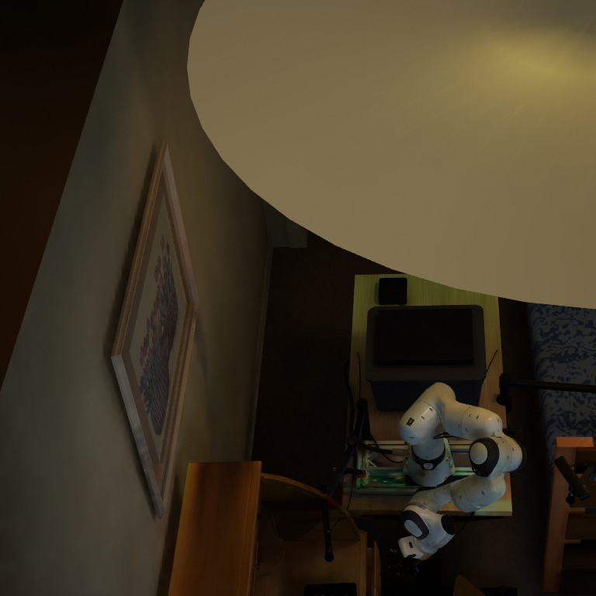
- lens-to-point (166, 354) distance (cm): 355
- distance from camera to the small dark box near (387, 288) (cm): 469
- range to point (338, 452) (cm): 515
